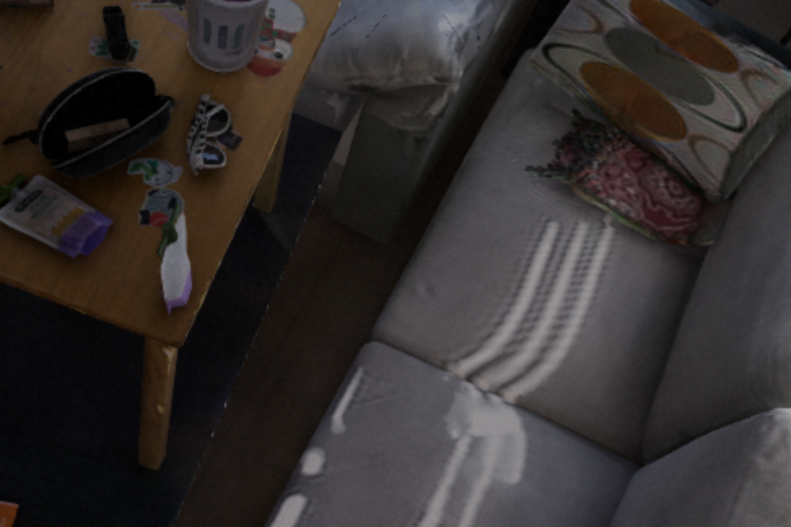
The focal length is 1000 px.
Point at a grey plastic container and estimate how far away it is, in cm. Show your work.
Location: (214, 41)
Edge pixels: (187, 34), (258, 34)
Size in the image = 258 - 187 = 71 px
True size ~ 9.1 cm
Distance from the camera = focal length * true size / size in the image = 1000 * 9.1 / 71 = 128.2 cm
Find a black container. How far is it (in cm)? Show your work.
Location: (103, 104)
Edge pixels: (45, 157), (154, 85)
Size in the image = sqrt((154 - 45)**2 + (157 - 85)**2) = 131 px
True size ~ 16.3 cm
Distance from the camera = focal length * true size / size in the image = 1000 * 16.3 / 131 = 124.4 cm
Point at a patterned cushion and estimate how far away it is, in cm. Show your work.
Location: (606, 47)
Edge pixels: (569, 3), (768, 145)
Size in the image = sqrt((768 - 569)**2 + (145 - 3)**2) = 244 px
True size ~ 49.5 cm
Distance from the camera = focal length * true size / size in the image = 1000 * 49.5 / 244 = 202.9 cm
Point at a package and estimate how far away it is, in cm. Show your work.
Location: (88, 230)
Edge pixels: (11, 192), (99, 244)
Size in the image = sqrt((99 - 11)**2 + (244 - 192)**2) = 102 px
True size ~ 11.4 cm
Distance from the camera = focal length * true size / size in the image = 1000 * 11.4 / 102 = 111.8 cm
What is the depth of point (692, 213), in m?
2.010
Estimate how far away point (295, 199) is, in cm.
188.4
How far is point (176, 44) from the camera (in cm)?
130.5
